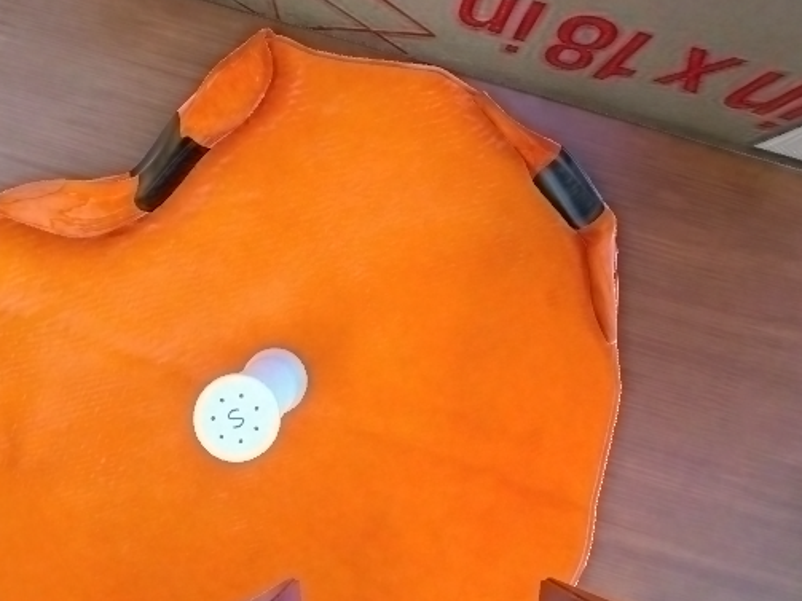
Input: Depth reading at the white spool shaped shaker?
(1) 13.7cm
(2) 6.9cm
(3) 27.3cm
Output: 1
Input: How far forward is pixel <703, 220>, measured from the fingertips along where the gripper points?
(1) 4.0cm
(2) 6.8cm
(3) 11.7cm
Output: 3
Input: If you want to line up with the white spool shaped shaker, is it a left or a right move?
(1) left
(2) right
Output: 1
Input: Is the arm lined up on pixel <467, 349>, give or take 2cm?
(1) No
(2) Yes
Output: 1
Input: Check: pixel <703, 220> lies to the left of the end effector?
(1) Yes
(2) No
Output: 2
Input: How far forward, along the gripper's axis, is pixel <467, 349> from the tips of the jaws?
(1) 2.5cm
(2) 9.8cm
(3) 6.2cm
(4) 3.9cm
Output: 2
